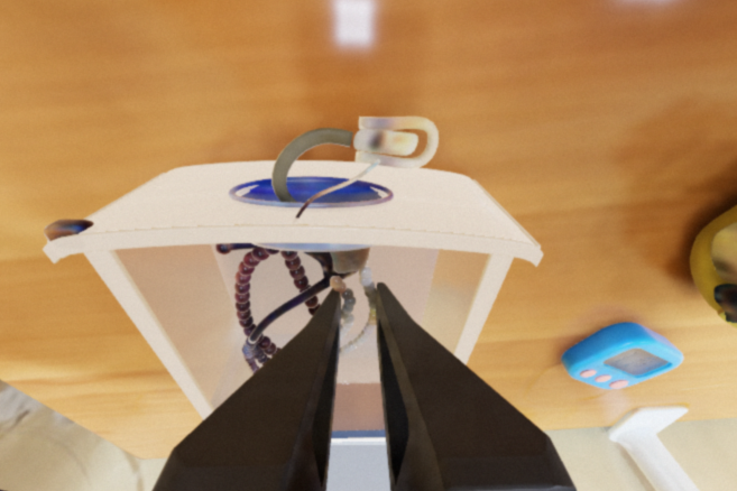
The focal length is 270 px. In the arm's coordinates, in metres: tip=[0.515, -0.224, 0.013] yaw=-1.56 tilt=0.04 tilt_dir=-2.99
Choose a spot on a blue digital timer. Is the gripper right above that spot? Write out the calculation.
Blue digital timer: pixel (639, 352)
Going straight down, the gripper lands at: (358, 256)
Offset right in the picture ≈ 0.197 m
Offset up in the picture ≈ -0.078 m
Picture right, in the arm's axes = (cos(yaw), sin(yaw)) = (cos(-1.56), sin(-1.56)) = (0.011, -1.000)
Picture up, in the arm's axes = (-sin(yaw), cos(yaw)) = (1.000, 0.011)
Move = offset right * picture right + offset up * picture up = 0.197 * (0.011, -1.000) + (-0.078) * (1.000, 0.011) = (-0.076, -0.198) m
Goal = tip + move = (0.515, -0.224) + (-0.076, -0.198) = (0.439, -0.422) m
Distance to move = sqrt((-0.076)^2 + (-0.198)^2) = 0.212 m
Lined up (within 0.02 m)? 0.212 >= 0.02, so no
